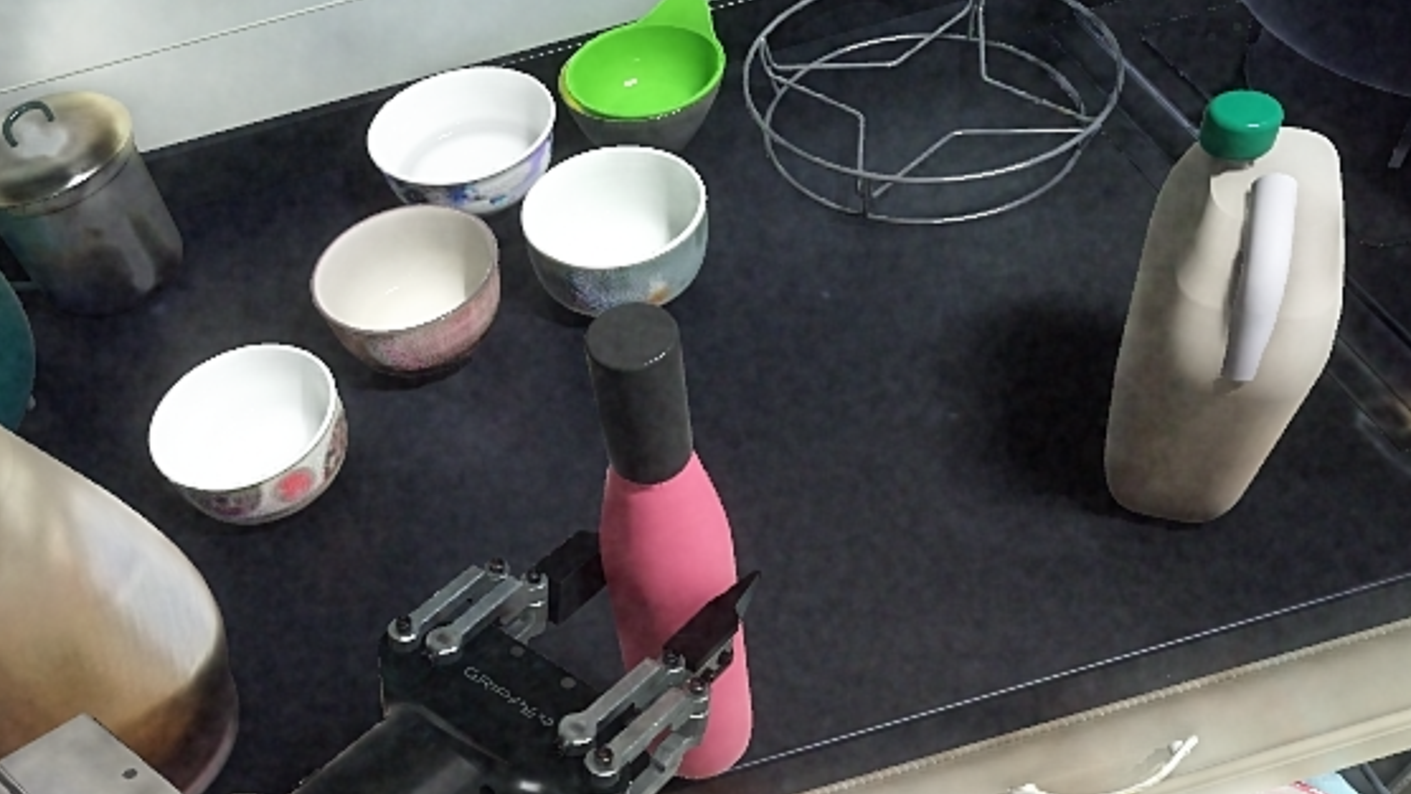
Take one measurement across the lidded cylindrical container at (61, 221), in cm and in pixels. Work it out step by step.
Real size ≈ 14.1 cm
Edge pixels: (13, 106), (102, 317)
Apparent size = sqrt((102 - 13)^2 + (317 - 106)^2) = 229 px
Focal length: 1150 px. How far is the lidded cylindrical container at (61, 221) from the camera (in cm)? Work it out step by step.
Depth = focal length * real size / apparent size = 1150 * 14.1 / 229 = 70.8 cm
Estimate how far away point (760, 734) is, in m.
0.531
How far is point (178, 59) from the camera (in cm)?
78.0
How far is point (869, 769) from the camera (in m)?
0.556
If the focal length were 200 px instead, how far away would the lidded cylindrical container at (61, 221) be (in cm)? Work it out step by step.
Depth = focal length * real size / apparent size = 200 * 14.1 / 229 = 12.3 cm
